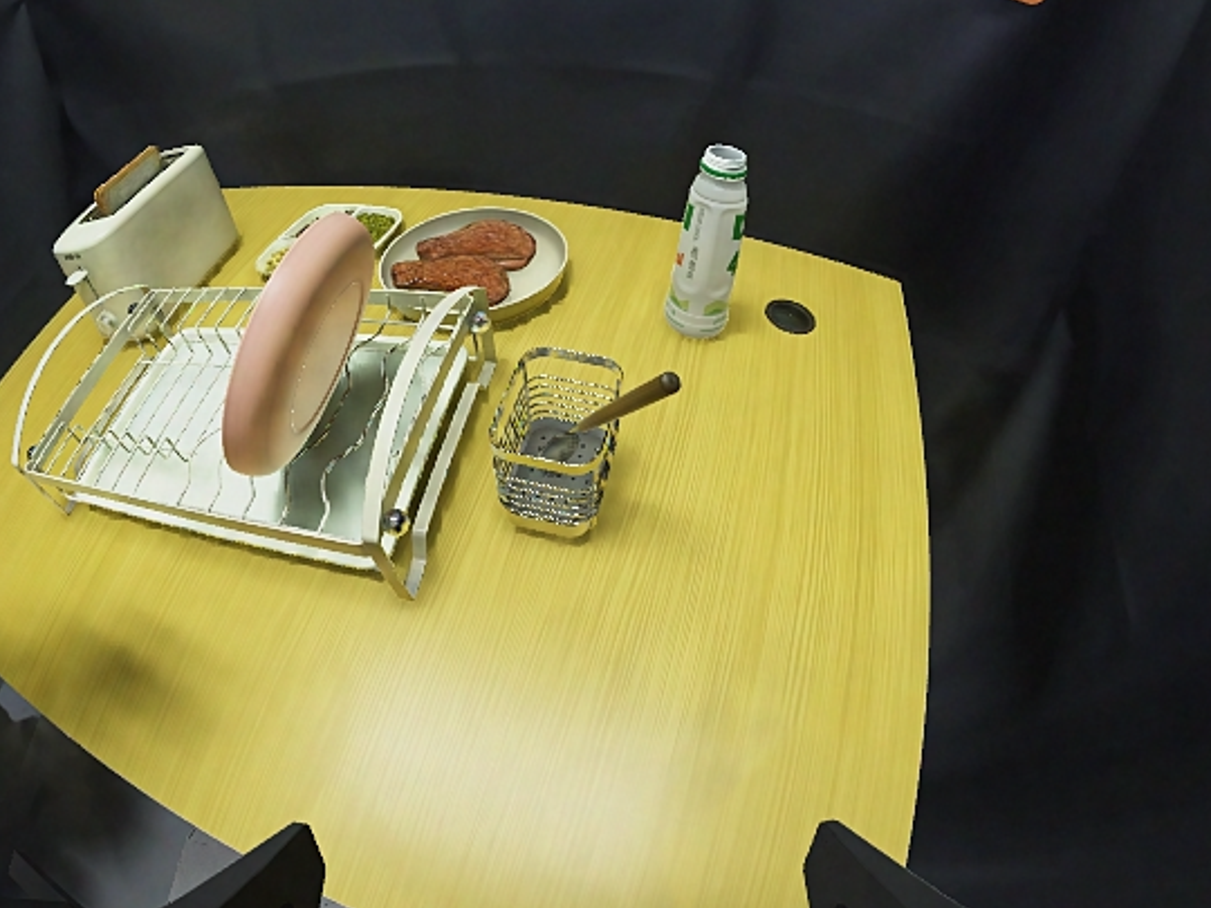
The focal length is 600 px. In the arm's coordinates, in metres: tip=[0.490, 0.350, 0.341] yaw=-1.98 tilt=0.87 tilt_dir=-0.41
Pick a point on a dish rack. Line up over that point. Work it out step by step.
Dish rack: pixel (386, 519)
Going straight down, the gripper lands at: (565, 845)
Offset right in the image ≈ -0.117 m
Offset up in the image ≈ 0.194 m
Image right, in the arm's axes = (cos(yaw), sin(yaw)) = (cos(-1.98), sin(-1.98)) = (-0.398, -0.917)
Image up, in the arm's axes = (-sin(yaw), cos(yaw)) = (0.917, -0.398)
Move = offset right × image right + offset up × image up = -0.117 × (-0.398, -0.917) + 0.194 × (0.917, -0.398) = (0.224, 0.030) m
Target = tip + move = (0.490, 0.350) + (0.224, 0.030) = (0.714, 0.380) m
Length of the move = √(0.224² + 0.030²) = 0.226 m
Lined up already (within 0.02 m)? 0.226 ≥ 0.02, so no
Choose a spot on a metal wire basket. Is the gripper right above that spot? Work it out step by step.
Metal wire basket: pixel (579, 471)
Going straight down, the gripper lands at: (565, 845)
Offset right in the image ≈ 0.007 m
Offset up in the image ≈ 0.223 m
Image right, in the arm's axes = (cos(yaw), sin(yaw)) = (cos(-1.98), sin(-1.98)) = (-0.398, -0.917)
Image up, in the arm's axes = (-sin(yaw), cos(yaw)) = (0.917, -0.398)
Move = offset right × image right + offset up × image up = 0.007 × (-0.398, -0.917) + 0.223 × (0.917, -0.398) = (0.202, -0.095) m
Target = tip + move = (0.490, 0.350) + (0.202, -0.095) = (0.692, 0.255) m
Length of the move = √(0.202² + (-0.095)²) = 0.223 m
Lined up (within 0.02 m)? 0.223 ≥ 0.02, so no
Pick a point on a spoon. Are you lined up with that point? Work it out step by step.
Spoon: pixel (552, 449)
Going straight down, the gripper lands at: (565, 845)
Offset right in the image ≈ -0.013 m
Offset up in the image ≈ 0.286 m
Image right, in the arm's axes = (cos(yaw), sin(yaw)) = (cos(-1.98), sin(-1.98)) = (-0.398, -0.917)
Image up, in the arm's axes = (-sin(yaw), cos(yaw)) = (0.917, -0.398)
Move = offset right × image right + offset up × image up = -0.013 × (-0.398, -0.917) + 0.286 × (0.917, -0.398) = (0.267, -0.102) m
Target = tip + move = (0.490, 0.350) + (0.267, -0.102) = (0.757, 0.248) m
Length of the move = √(0.267² + (-0.102)²) = 0.286 m
Lined up (within 0.02 m)? 0.286 ≥ 0.02, so no
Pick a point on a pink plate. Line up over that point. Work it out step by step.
Pink plate: pixel (330, 272)
Going straight down, the gripper lands at: (565, 845)
Offset right in the image ≈ -0.148 m
Offset up in the image ≈ 0.300 m
Image right, in the arm's axes = (cos(yaw), sin(yaw)) = (cos(-1.98), sin(-1.98)) = (-0.398, -0.917)
Image up, in the arm's axes = (-sin(yaw), cos(yaw)) = (0.917, -0.398)
Move = offset right × image right + offset up × image up = -0.148 × (-0.398, -0.917) + 0.300 × (0.917, -0.398) = (0.334, 0.016) m
Target = tip + move = (0.490, 0.350) + (0.334, 0.016) = (0.824, 0.366) m
Length of the move = √(0.334² + 0.016²) = 0.334 m
Lined up already (within 0.02 m)? 0.334 ≥ 0.02, so no
